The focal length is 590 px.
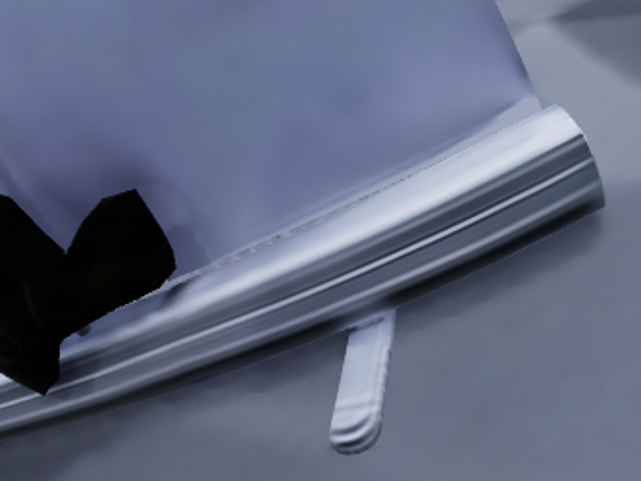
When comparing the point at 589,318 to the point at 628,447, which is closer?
the point at 628,447

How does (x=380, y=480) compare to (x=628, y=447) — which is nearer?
(x=628, y=447)

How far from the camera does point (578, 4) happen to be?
2.462 feet

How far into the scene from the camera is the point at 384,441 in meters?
0.38

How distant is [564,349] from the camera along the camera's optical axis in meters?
0.36

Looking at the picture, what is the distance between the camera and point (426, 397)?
1.280 ft

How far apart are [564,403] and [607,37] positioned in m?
0.50

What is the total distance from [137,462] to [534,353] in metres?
0.33

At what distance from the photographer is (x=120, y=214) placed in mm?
419

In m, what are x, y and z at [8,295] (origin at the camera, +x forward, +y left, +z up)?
(0.430, 0.249, -0.051)

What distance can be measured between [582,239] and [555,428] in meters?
0.16

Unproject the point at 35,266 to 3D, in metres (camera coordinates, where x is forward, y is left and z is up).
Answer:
(0.416, 0.217, -0.024)

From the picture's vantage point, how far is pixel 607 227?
421 mm

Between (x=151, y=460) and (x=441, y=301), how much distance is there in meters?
0.27

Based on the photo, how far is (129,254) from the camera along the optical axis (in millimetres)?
428

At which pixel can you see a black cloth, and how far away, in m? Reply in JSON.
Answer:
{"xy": [91, 283], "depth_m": 0.426}

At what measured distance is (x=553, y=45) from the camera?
2.283 ft
